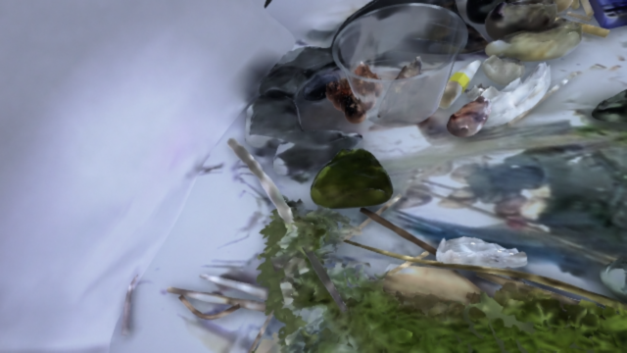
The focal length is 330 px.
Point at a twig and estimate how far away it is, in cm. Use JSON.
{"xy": [259, 291], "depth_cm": 25.9}
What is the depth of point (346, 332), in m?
0.216
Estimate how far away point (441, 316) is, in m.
0.207
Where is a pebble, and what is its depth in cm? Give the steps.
Position in the image: (456, 125)
Edges: (451, 134), (491, 102)
Apparent size = √((491 − 451)² + (134 − 102)²) = 51 px
Physical size ≈ 4.5 cm
Depth = focal length × physical size ÷ apparent size = 330 × 4.5 ÷ 51 = 29.1 cm
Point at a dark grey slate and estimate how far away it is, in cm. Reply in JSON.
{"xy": [306, 66], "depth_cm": 40.2}
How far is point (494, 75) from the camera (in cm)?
32.7
